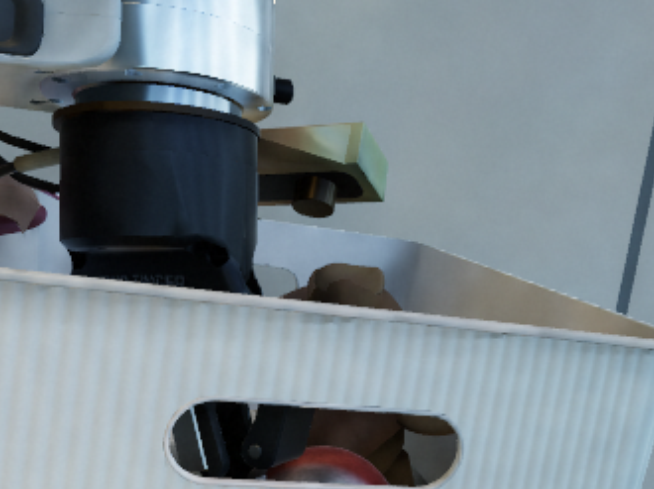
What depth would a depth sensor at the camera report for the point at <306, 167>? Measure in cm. 36.5 cm.
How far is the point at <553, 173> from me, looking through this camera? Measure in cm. 78.2 cm.
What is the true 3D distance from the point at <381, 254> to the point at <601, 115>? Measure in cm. 27.7 cm.
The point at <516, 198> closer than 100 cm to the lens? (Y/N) Y.
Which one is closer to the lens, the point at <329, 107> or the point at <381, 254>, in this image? The point at <381, 254>.
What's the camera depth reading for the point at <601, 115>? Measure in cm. 76.1 cm.
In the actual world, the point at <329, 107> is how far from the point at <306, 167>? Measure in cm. 54.1 cm.
